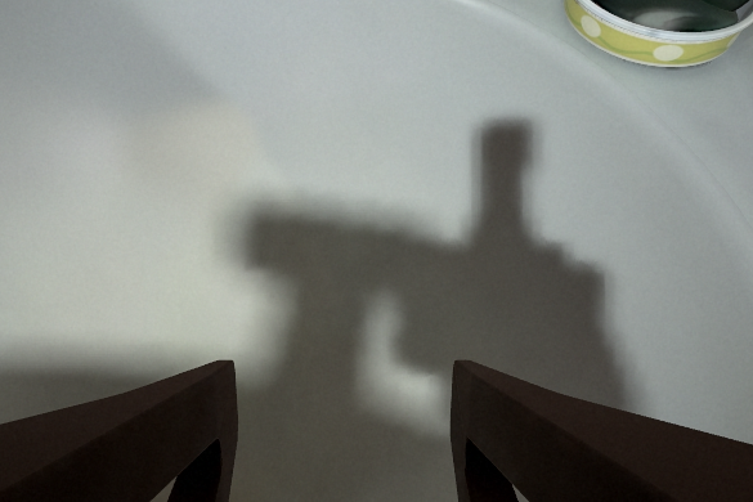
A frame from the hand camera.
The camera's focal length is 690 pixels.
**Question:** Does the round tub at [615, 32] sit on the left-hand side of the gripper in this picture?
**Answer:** no

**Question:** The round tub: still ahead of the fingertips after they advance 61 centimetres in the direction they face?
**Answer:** no

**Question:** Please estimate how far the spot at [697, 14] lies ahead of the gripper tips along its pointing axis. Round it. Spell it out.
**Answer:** thirty-one centimetres

